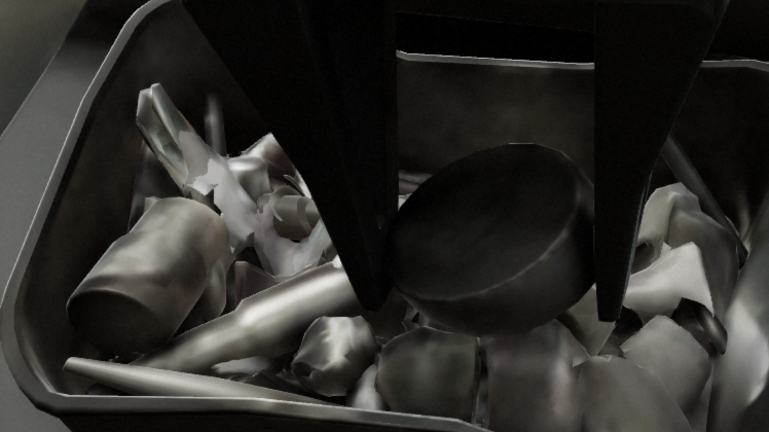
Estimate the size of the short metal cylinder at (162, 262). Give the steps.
Physical size ≈ 3.9 cm
Opposite edges: (96, 348), (207, 205)
Apparent size = √((207 − 96)² + (348 − 205)²) = 181 px
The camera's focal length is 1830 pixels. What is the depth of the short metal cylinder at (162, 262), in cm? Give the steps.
Distance = focal length × physical size / apparent size = 1830 × 3.9 / 181 = 39.4 cm
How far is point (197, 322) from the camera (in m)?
0.386
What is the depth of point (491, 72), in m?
0.411
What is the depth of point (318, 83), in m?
0.299
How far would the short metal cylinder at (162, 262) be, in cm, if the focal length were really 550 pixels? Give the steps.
Distance = focal length × physical size / apparent size = 550 × 3.9 / 181 = 11.9 cm
